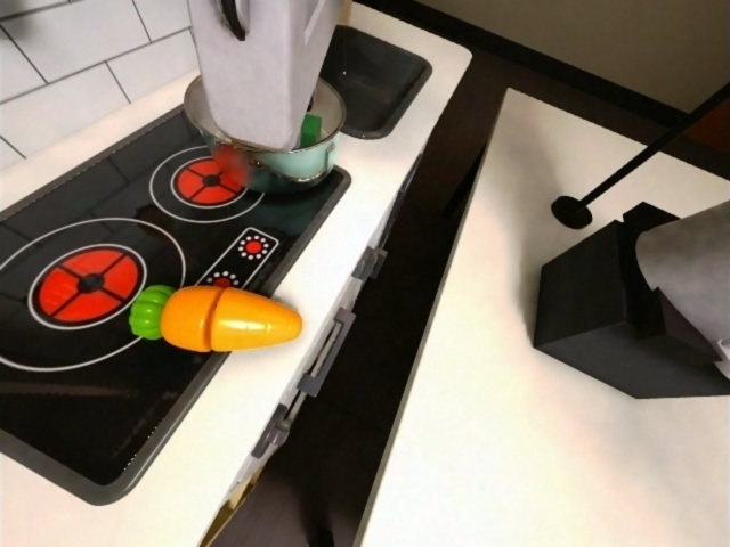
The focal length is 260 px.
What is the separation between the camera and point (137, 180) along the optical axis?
0.210 meters

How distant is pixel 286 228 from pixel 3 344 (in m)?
0.173

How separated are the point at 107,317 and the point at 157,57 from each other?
0.266 meters

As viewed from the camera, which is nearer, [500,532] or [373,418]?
[500,532]

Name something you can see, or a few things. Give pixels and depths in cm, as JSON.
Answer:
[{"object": "carrot", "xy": [270, 325], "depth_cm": 14.7}]

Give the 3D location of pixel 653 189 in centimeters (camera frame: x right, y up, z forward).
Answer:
(63.3, 18.4, 56.7)

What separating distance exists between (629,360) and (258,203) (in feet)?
1.332

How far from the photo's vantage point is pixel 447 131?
131.6cm

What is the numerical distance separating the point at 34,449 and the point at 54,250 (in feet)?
0.399

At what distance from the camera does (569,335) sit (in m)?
0.287

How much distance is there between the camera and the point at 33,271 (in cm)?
16.5

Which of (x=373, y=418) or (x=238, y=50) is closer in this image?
(x=238, y=50)

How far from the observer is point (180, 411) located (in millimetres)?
145

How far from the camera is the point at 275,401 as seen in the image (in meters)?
0.157

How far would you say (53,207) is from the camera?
18.7 cm

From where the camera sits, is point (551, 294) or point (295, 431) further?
point (295, 431)

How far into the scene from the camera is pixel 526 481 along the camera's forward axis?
26.4 cm

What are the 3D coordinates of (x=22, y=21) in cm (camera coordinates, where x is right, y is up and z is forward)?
(-23.4, 17.2, 17.6)
